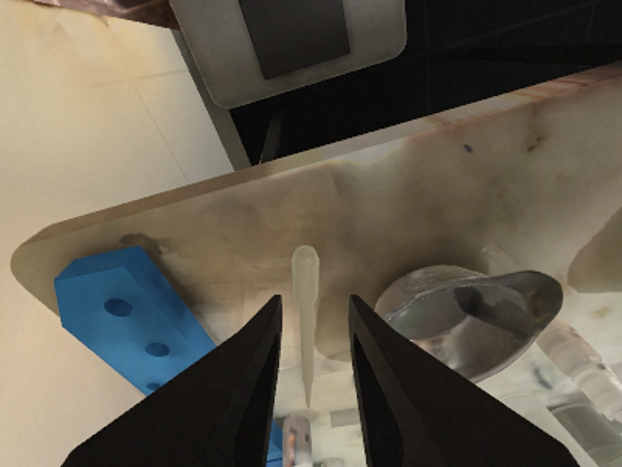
Straight-line distance, the blue rack located at <120, 311> to point <221, 205>: 7.1 centimeters.
Straight-line distance, the thin plastic dropper located at <303, 266> to point <587, 24>: 119.5 centimeters.
Straight-line distance, point <532, 41> to point <317, 416>: 110.4 centimeters.
Straight-line distance, point <486, 193> to point <75, 222>: 19.0 centimeters.
Of the two, point <486, 193> and point <566, 343>, the one nearest the camera is point <486, 193>.
From the camera, point <317, 416> is more distant than the thin plastic dropper located at <303, 266> by 10.7 centimeters.
Of the two, point <587, 24> and the blue rack located at <120, 311>, the one nearest the camera is the blue rack located at <120, 311>.
